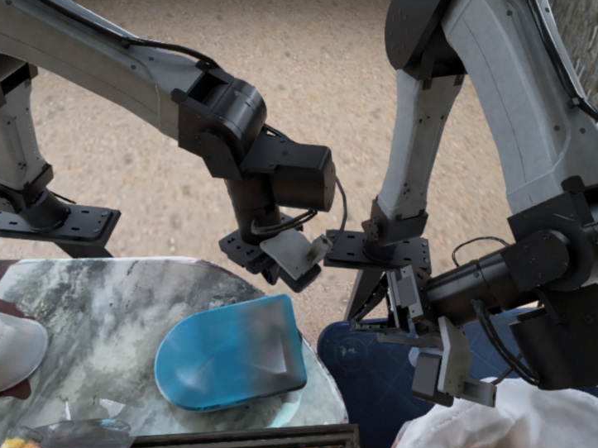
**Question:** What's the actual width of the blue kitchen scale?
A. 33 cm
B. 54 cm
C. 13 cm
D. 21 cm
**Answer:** D

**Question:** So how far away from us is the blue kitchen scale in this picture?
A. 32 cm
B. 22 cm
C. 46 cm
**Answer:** C

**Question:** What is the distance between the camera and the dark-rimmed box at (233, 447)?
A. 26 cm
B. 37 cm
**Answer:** A

